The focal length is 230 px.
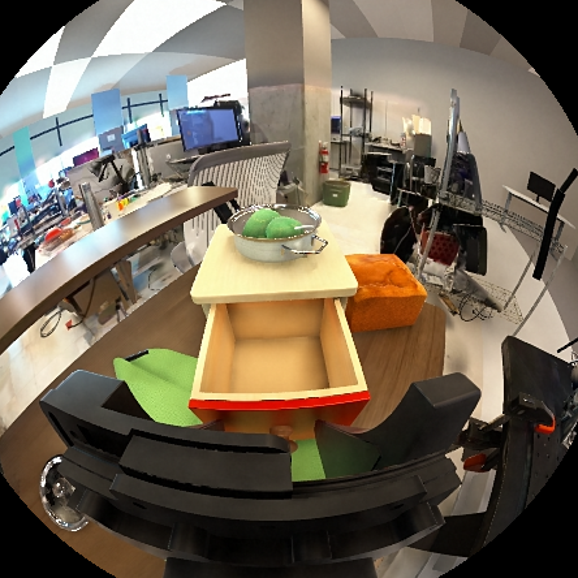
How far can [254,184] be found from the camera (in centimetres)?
70.3

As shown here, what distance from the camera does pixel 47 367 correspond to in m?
0.824

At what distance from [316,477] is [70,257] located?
40.2 cm

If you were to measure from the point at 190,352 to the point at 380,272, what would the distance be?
0.873 ft

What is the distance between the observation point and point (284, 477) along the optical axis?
2.7cm

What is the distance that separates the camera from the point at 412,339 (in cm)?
27.9

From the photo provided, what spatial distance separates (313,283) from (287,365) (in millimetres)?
101

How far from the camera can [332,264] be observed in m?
0.218

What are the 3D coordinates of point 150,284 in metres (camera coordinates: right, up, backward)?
(-1.022, 0.029, -1.492)

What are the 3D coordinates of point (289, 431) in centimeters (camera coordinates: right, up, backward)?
(0.2, -10.3, -14.5)

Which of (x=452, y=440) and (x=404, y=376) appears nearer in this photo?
(x=452, y=440)

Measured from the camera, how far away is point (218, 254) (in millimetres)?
236

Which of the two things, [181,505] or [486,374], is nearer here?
[181,505]

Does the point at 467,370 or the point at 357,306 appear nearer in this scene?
the point at 357,306

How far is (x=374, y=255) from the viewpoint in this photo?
0.338 metres

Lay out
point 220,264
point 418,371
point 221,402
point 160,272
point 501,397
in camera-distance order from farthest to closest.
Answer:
1. point 160,272
2. point 501,397
3. point 418,371
4. point 220,264
5. point 221,402

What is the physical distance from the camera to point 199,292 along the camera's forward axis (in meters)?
0.188

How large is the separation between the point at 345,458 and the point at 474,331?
1605 millimetres

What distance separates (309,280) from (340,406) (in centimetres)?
10.8

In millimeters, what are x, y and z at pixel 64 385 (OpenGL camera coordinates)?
(-55, -25, -34)

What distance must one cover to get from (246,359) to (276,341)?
0.042m

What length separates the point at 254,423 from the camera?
140 millimetres

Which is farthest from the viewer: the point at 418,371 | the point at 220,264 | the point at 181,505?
the point at 418,371
